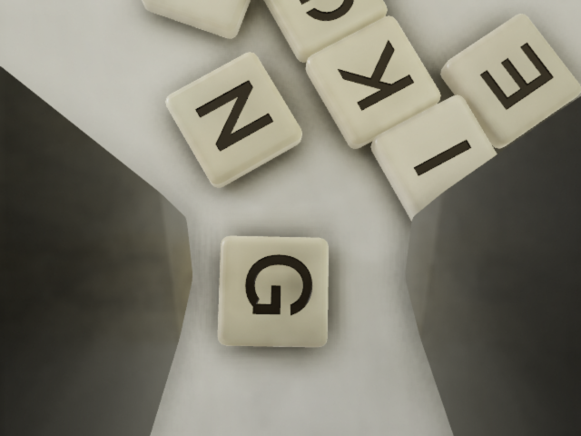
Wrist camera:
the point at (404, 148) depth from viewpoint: 10.8 centimetres
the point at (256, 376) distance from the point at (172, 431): 1.7 centimetres
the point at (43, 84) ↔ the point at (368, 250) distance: 6.8 centimetres
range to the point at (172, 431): 10.5 centimetres
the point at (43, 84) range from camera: 11.3 centimetres
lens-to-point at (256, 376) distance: 10.7 centimetres
